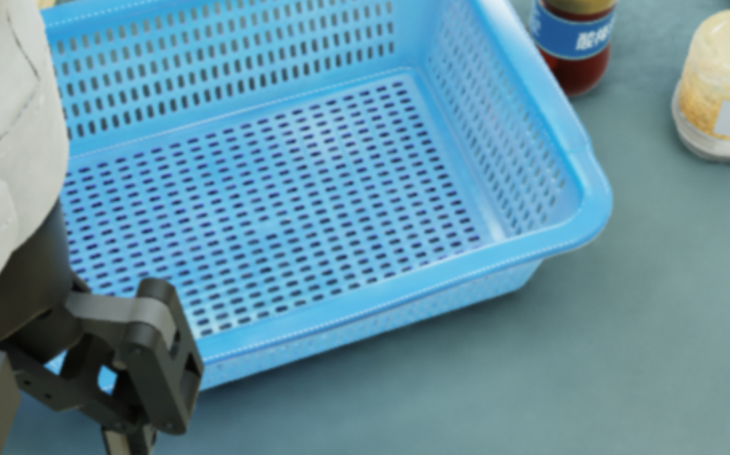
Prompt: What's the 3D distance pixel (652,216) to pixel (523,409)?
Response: 169 mm

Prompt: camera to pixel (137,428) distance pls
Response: 551 mm

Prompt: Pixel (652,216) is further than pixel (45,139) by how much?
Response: 608 mm

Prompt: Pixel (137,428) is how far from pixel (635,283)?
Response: 519 mm

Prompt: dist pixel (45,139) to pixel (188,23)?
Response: 593 mm

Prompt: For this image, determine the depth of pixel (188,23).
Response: 1011 mm

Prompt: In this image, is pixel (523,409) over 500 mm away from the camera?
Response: Yes

